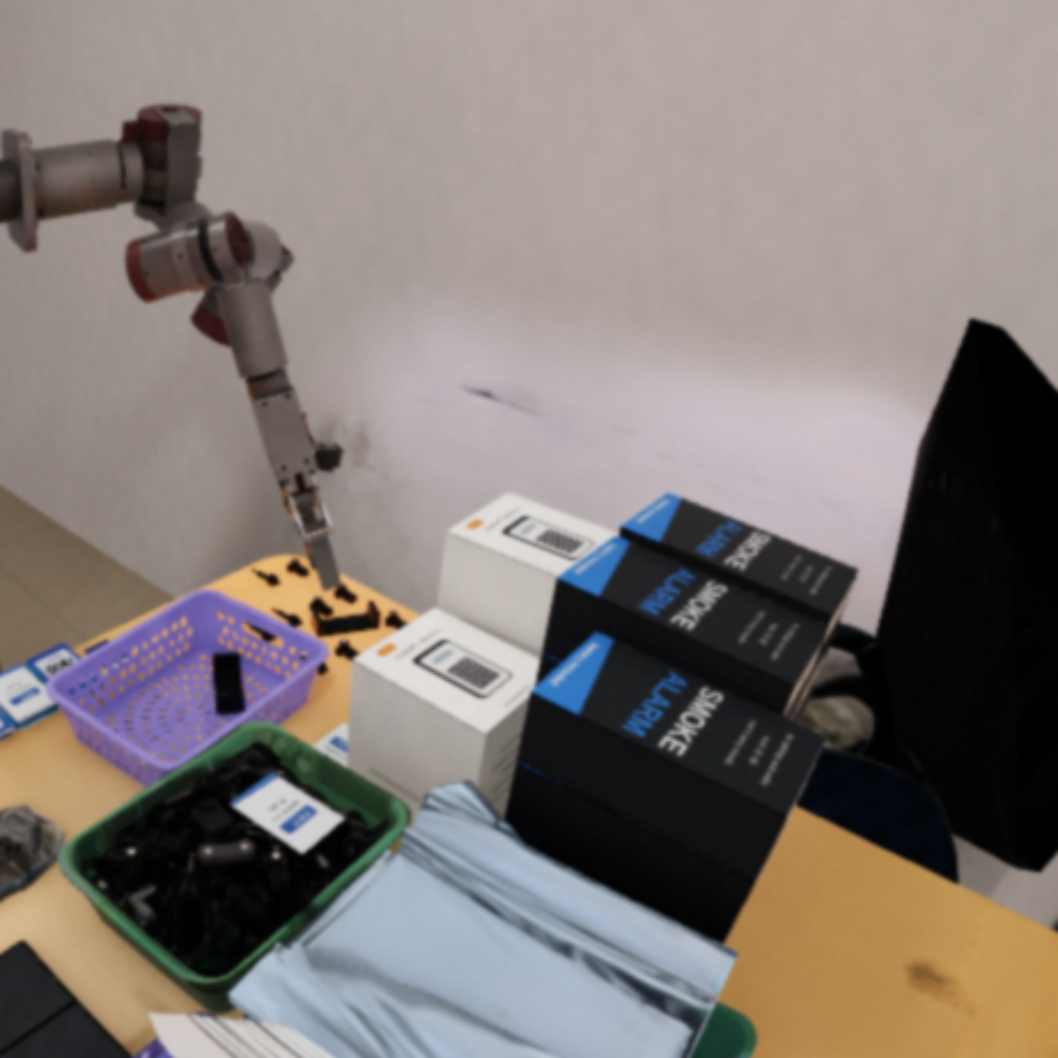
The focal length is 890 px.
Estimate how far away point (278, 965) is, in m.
0.486
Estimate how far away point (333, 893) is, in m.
0.604
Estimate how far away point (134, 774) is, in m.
0.749
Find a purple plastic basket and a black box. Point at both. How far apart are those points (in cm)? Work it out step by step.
Purple plastic basket: pixel (200, 611), depth ≈ 92.8 cm
Black box: pixel (712, 625), depth ≈ 60.1 cm
Offset across the image ≈ 45.8 cm
Depth offset = 92.8 - 60.1 = 32.7 cm
Total distance = sqrt(offset across the image^2 + depth offset^2) = sqrt(45.8^2 + 32.7^2) = 56.3 cm
